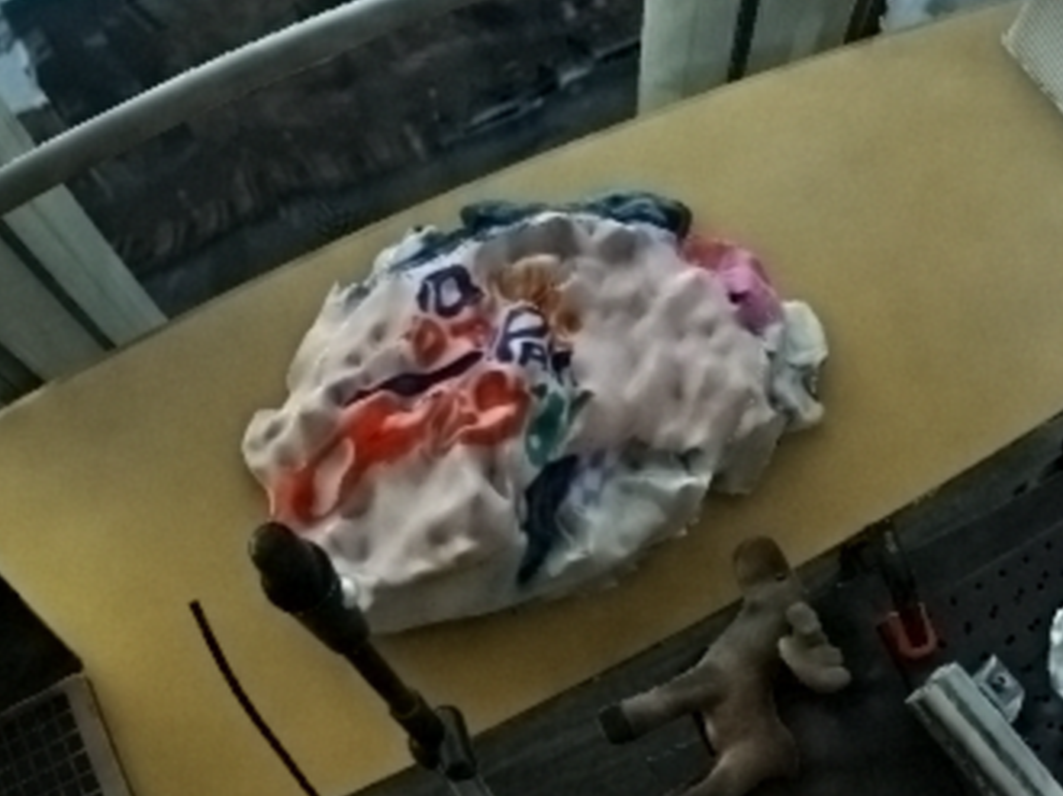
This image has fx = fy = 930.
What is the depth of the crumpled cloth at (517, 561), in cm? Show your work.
Physical size ≈ 22.6 cm
Endpoints: (427, 625), (673, 453)
Apparent size = √((673 − 427)² + (625 − 453)²) = 300 px
Depth = focal length × physical size ÷ apparent size = 930 × 22.6 ÷ 300 = 70.1 cm
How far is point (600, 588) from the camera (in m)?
0.710
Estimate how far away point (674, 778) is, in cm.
132.8
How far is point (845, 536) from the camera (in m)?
0.736
